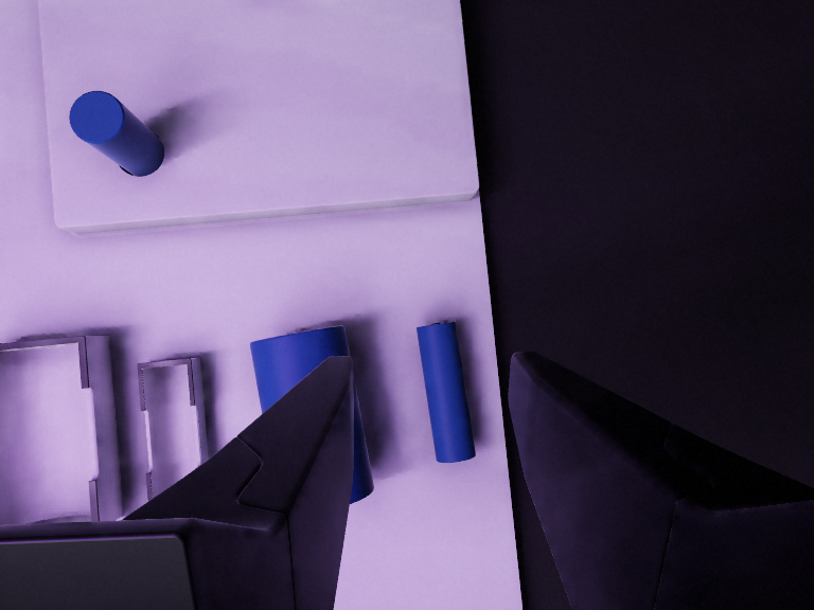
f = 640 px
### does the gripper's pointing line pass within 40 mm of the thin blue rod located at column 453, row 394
No.

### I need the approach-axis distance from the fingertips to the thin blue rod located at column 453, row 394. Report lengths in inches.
Looks like 3.8 in.

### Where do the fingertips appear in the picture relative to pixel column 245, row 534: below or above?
The fingertips appear above pixel column 245, row 534 in the picture.

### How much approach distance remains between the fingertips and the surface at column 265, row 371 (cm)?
Something like 8.7 cm.

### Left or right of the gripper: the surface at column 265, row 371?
Left.

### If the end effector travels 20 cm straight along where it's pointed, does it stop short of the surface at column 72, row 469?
No.

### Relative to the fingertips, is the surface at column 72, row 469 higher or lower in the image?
The surface at column 72, row 469 is lower in the image.

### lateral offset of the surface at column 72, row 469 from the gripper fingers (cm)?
Roughly 11.9 cm left.

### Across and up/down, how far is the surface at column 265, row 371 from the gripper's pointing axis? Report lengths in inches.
Move the gripper 1.8 in left and 1.8 in down.

